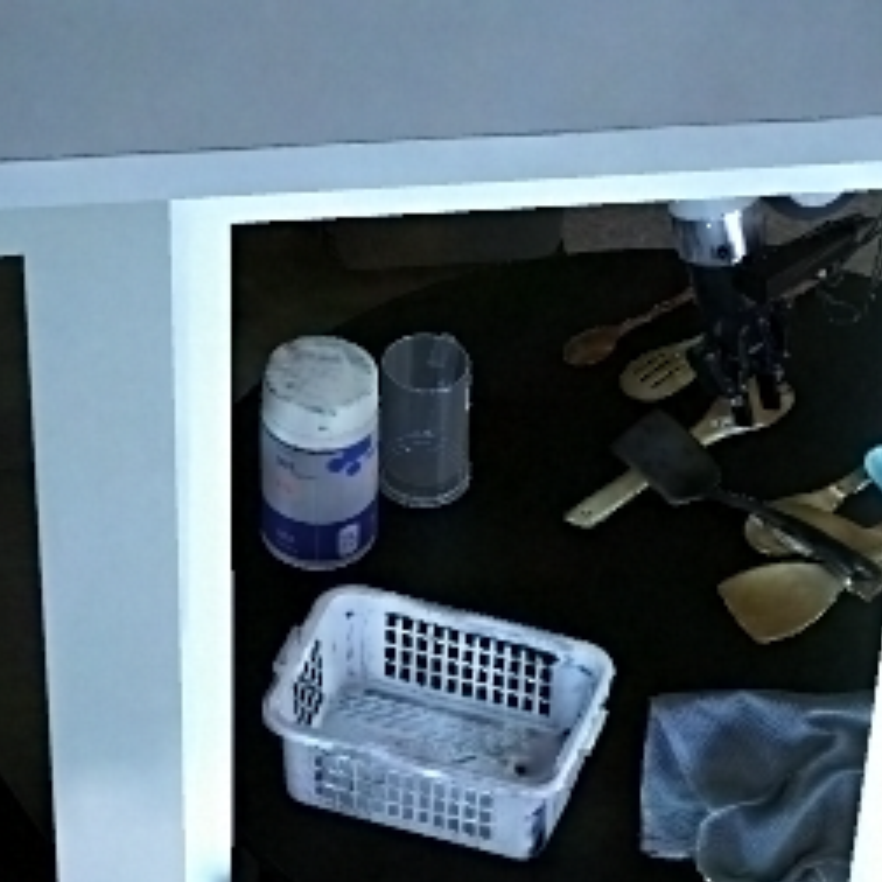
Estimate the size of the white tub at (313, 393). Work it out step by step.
Real size ~ 23.1 cm
Edge pixels: (320, 336), (320, 570)
Apparent size = 570 - 336 = 234 px
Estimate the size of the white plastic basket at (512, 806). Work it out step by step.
Real size ~ 28.9 cm
Edge pixels: (276, 678), (583, 758)
Apparent size = sqrt((583 - 276)**2 + (758 - 678)**2) = 317 px
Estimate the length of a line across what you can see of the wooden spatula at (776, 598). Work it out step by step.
Real size ~ 11.3 cm
Edge pixels: (735, 619), (836, 568)
Apparent size = sqrt((836 - 735)**2 + (619 - 568)**2) = 113 px
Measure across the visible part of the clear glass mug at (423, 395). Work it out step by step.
Real size ~ 17.0 cm
Edge pixels: (423, 333), (423, 507)
Apparent size = 507 - 333 = 174 px
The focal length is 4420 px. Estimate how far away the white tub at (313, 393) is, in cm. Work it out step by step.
Distance from the camera = focal length * real size / apparent size = 4420 * 23.1 / 234 = 436.3 cm
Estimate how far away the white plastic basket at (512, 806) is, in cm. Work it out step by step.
Distance from the camera = focal length * real size / apparent size = 4420 * 28.9 / 317 = 403.0 cm
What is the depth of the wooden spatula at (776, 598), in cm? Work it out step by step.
Distance from the camera = focal length * real size / apparent size = 4420 * 11.3 / 113 = 442.0 cm
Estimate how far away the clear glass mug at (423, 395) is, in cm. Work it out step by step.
Distance from the camera = focal length * real size / apparent size = 4420 * 17.0 / 174 = 431.8 cm
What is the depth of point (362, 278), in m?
5.703
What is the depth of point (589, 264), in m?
4.599
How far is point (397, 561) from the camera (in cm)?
426.0
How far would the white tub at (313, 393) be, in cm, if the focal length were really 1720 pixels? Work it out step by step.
Distance from the camera = focal length * real size / apparent size = 1720 * 23.1 / 234 = 169.8 cm
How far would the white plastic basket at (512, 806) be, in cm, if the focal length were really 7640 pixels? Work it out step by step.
Distance from the camera = focal length * real size / apparent size = 7640 * 28.9 / 317 = 696.5 cm
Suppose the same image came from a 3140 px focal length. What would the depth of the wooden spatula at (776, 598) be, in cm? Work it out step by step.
Distance from the camera = focal length * real size / apparent size = 3140 * 11.3 / 113 = 314.0 cm
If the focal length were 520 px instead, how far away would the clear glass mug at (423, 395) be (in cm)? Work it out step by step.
Distance from the camera = focal length * real size / apparent size = 520 * 17.0 / 174 = 50.8 cm
